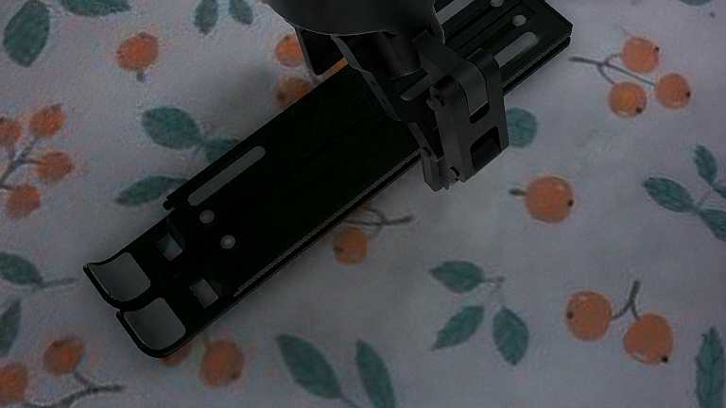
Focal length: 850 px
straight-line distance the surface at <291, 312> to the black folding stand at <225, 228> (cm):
5
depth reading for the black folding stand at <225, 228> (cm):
42
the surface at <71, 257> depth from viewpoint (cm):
43
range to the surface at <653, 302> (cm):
40
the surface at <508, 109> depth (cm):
45
